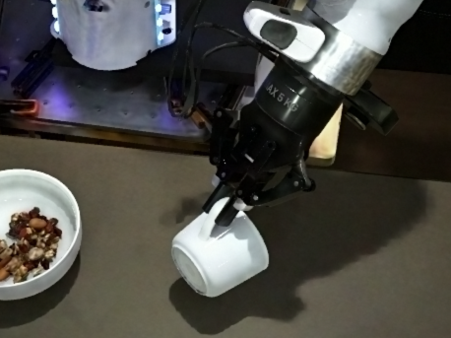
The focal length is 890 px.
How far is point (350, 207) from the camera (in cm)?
107.1
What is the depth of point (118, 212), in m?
1.089
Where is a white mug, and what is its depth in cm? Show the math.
Position in the image: (236, 253)
Endpoints: (195, 219), (242, 282)
Apparent size = √((242 - 195)² + (282 - 219)²) = 79 px
True size ≈ 8.3 cm
Distance = focal length × true size / apparent size = 890 × 8.3 / 79 = 93.5 cm
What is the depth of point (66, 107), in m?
1.279
